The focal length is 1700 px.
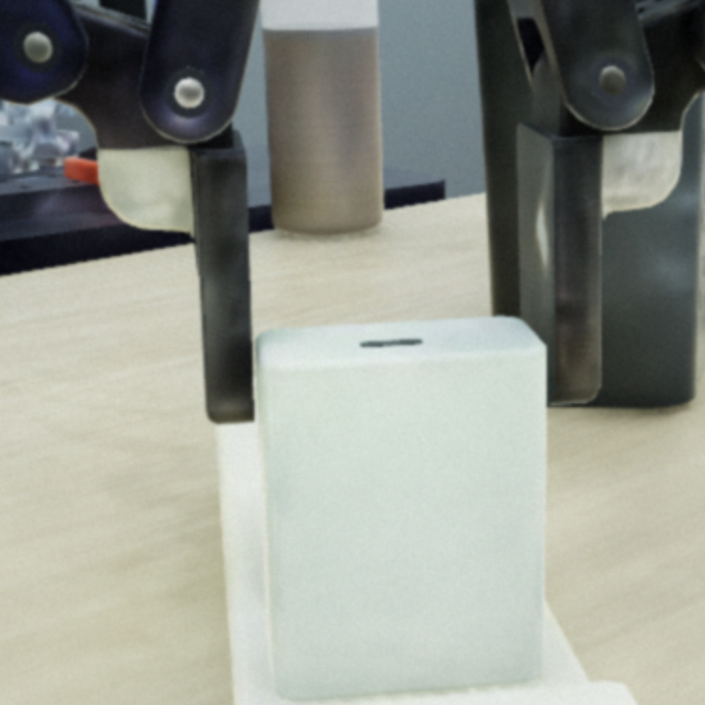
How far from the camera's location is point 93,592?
341mm

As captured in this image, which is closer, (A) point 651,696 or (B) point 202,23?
(B) point 202,23

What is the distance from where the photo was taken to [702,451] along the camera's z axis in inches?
16.38

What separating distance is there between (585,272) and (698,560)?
0.438ft

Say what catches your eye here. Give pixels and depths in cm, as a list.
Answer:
- white plug [360, 557]: 22.6 cm
- half full sauce bottle [319, 59]: 69.6 cm

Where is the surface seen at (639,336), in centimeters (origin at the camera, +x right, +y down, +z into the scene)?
(7.6, -0.4, 44.4)

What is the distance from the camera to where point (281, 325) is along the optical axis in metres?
0.564

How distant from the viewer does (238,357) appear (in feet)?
0.748

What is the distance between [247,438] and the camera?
0.351 meters

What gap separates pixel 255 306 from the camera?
59.3cm

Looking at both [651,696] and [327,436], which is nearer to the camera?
[327,436]

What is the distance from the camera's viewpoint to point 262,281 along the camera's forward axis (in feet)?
2.077

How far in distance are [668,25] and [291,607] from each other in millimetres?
93

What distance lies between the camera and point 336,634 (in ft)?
0.749

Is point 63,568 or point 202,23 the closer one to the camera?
point 202,23

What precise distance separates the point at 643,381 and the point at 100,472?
5.63 inches

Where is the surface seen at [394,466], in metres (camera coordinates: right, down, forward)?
(0.006, 0.015, 0.223)
